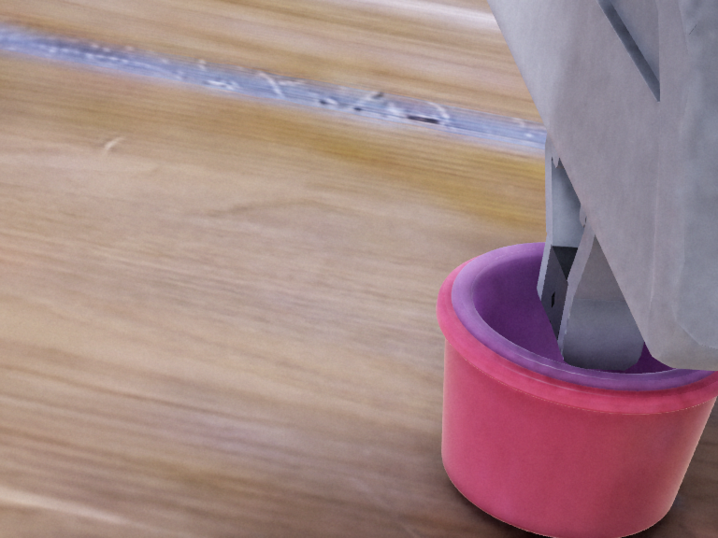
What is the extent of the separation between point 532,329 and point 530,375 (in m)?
0.056

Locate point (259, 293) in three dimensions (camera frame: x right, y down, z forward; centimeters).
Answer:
(-2.6, 0.7, 53.2)

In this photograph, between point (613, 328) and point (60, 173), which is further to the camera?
point (60, 173)

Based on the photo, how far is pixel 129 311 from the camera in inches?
20.25

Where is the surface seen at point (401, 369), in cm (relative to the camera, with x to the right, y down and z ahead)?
(1.1, 2.5, 50.7)

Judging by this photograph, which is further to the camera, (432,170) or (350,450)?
(432,170)

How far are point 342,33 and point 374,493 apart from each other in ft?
0.926

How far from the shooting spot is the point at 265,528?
1.441ft

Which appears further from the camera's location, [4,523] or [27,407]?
[27,407]

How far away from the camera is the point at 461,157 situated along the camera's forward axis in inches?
24.62

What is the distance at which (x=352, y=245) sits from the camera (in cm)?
56.3

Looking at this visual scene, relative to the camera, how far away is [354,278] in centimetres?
54.6

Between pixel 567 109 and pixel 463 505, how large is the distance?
101 mm

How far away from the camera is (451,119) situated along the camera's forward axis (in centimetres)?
65.1

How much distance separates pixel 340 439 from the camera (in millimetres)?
474

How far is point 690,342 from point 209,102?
325mm

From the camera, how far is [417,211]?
588mm
